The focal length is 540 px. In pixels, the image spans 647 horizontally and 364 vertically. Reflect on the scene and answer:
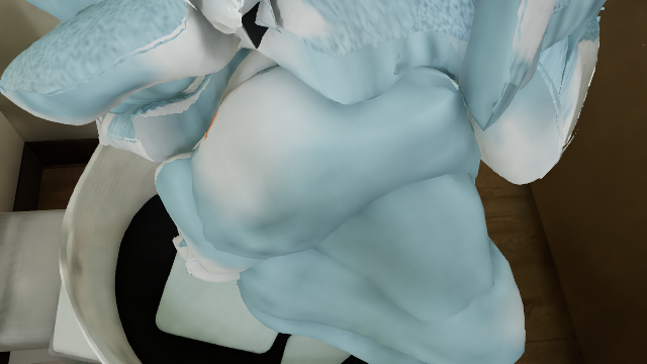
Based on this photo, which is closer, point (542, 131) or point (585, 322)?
point (542, 131)

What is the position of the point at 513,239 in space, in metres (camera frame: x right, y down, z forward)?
(0.500, 0.151, 1.426)

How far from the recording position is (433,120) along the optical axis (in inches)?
8.96

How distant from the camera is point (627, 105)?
39.68 inches

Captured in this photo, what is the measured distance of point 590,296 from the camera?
45.69 inches

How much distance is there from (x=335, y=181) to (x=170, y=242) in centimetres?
48.4

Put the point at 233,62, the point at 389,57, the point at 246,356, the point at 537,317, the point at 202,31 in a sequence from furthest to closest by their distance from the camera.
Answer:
the point at 537,317 > the point at 246,356 > the point at 233,62 > the point at 389,57 > the point at 202,31

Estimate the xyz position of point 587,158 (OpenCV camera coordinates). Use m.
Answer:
(0.558, -0.050, 1.141)

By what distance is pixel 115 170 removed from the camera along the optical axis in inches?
24.10

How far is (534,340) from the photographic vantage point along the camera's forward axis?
4.277 feet

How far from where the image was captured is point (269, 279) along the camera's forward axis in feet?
1.225

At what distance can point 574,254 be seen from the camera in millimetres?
1213

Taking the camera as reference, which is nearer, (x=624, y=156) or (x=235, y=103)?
(x=235, y=103)

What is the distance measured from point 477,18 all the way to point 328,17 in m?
0.063

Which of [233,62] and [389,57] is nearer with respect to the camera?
[389,57]

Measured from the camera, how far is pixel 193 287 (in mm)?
634

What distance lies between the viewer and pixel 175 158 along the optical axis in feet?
1.086

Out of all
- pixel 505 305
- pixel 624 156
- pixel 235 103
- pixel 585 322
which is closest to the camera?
pixel 235 103

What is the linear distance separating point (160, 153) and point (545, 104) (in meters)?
0.245

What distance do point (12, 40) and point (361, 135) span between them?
105.6cm

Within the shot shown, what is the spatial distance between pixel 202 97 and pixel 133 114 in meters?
0.059

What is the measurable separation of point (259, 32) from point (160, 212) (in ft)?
1.746

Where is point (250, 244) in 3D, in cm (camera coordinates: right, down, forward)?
(-4.2, 3.6, 31.0)
